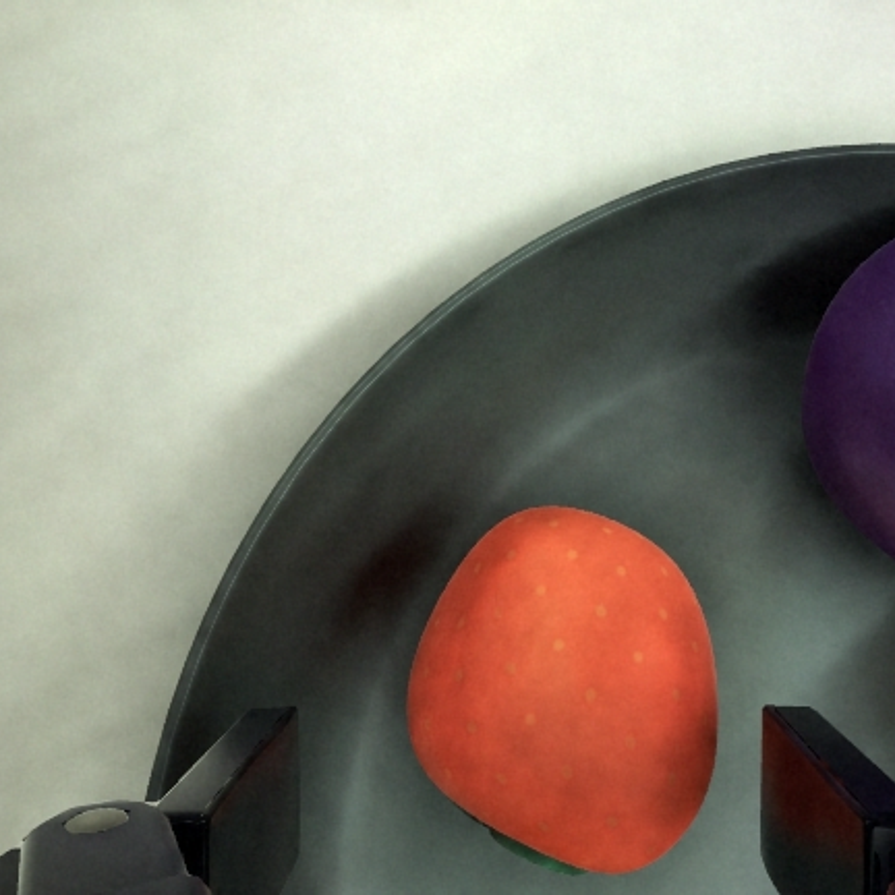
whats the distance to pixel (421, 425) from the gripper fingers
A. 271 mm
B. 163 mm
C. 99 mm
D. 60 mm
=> D.
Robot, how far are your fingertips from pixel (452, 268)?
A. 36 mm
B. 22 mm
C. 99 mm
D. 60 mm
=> C.
